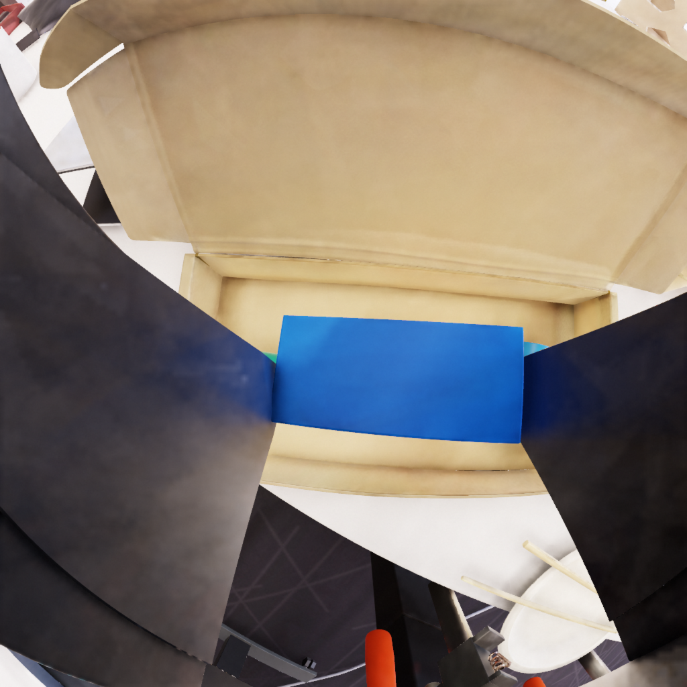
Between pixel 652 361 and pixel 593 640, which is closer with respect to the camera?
pixel 652 361

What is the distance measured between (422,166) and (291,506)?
3.301 ft

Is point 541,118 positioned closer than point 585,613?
Yes

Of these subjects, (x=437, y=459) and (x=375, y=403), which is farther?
(x=437, y=459)

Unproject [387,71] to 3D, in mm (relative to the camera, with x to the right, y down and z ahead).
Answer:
(15, -93, 94)

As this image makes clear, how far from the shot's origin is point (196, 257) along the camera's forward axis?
18.1cm

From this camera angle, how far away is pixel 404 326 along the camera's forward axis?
8.0 cm

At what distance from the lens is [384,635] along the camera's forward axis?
21.5 centimetres

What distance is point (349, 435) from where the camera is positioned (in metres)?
0.21

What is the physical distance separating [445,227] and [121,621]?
6.65 inches

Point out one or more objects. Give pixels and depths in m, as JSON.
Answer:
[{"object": "wooden chopstick", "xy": [552, 613], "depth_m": 0.178}, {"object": "long blue block", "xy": [329, 360], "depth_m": 0.081}]

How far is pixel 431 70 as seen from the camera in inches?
3.60

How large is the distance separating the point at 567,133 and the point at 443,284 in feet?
0.37

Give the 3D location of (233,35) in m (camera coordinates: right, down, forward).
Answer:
(-0.038, -0.105, 0.083)

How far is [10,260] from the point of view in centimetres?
1.4

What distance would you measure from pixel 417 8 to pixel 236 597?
135.0 centimetres

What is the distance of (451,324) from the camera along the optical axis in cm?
7.7

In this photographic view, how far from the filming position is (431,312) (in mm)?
215
